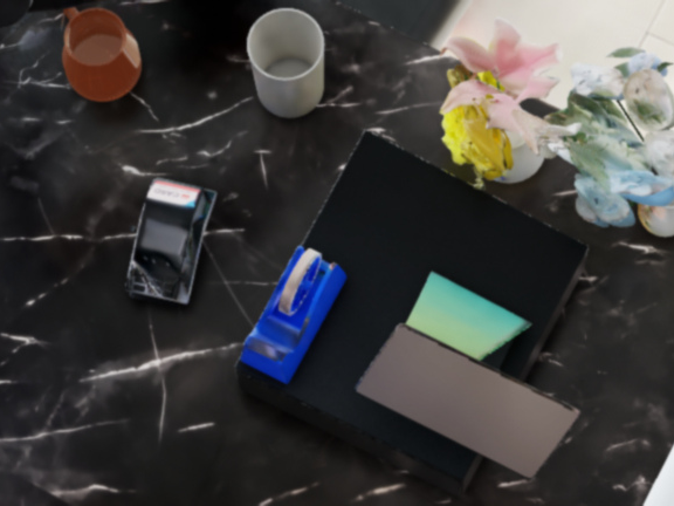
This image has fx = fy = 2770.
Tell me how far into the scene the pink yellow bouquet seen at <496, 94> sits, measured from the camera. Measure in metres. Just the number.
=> 3.46
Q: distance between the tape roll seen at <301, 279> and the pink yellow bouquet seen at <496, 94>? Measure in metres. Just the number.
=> 0.35
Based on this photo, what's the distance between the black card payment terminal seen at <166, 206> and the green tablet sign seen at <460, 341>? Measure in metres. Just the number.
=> 0.46
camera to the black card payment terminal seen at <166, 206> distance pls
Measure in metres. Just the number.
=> 3.55
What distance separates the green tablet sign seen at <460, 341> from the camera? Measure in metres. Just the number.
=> 3.32
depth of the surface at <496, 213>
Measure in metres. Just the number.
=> 3.50
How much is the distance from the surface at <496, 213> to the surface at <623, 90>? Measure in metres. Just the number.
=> 0.22
